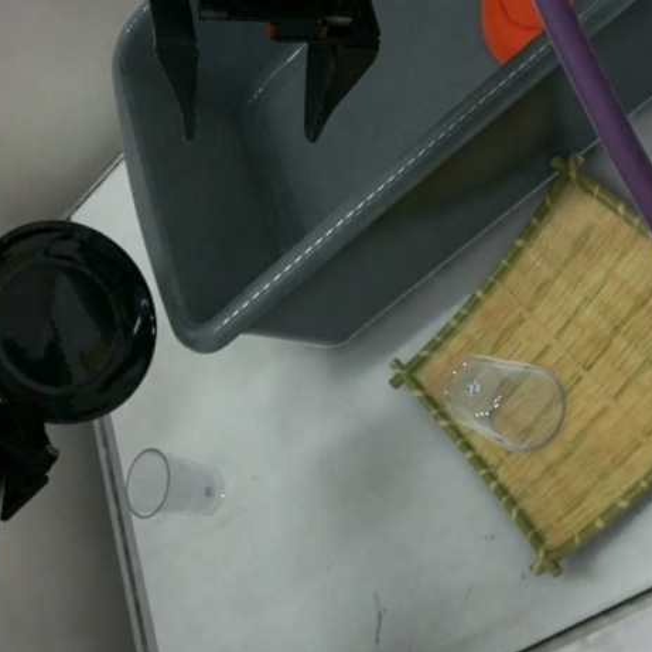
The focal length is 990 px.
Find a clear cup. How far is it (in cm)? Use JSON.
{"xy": [501, 391], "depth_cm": 66.1}
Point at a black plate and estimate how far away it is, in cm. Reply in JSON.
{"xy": [62, 341], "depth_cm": 75.8}
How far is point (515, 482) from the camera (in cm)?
72.4
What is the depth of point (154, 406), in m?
1.04
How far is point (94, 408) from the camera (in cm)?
76.6
